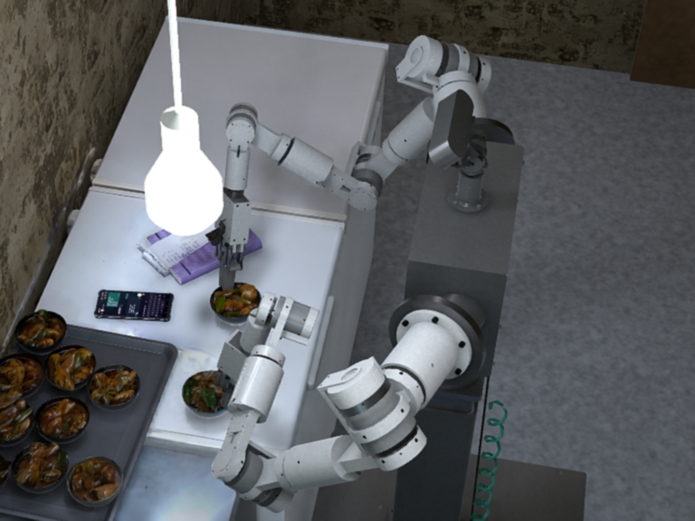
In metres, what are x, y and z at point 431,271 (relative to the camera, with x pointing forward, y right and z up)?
(2.307, 0.136, -0.018)

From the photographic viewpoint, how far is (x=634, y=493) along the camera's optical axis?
380.5cm

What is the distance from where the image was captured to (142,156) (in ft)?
11.23

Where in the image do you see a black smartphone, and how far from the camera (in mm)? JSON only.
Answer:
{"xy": [113, 304], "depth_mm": 3070}

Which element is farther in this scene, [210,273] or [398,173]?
[398,173]

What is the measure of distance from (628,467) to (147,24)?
1775 mm

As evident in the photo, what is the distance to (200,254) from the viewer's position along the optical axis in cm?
316.5

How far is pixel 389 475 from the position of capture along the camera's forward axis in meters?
3.30

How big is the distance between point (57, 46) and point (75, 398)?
0.82 metres

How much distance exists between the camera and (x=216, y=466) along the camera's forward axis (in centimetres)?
240.3

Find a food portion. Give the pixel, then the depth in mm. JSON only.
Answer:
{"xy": [50, 428], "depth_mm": 2792}

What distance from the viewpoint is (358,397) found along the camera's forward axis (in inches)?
82.73

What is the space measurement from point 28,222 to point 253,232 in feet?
1.65

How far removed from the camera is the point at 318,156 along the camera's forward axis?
9.635 feet

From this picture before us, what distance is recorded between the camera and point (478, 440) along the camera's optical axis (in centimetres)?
391.2

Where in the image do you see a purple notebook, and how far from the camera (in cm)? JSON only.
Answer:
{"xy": [190, 272], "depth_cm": 312.5}

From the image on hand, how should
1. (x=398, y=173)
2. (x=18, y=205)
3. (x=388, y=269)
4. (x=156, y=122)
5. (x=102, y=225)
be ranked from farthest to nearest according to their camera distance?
(x=398, y=173) > (x=388, y=269) > (x=156, y=122) > (x=102, y=225) > (x=18, y=205)

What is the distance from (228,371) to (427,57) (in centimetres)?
70.4

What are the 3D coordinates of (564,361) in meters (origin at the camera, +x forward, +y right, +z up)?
(4.121, 0.627, -0.292)

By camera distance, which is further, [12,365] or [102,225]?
[102,225]
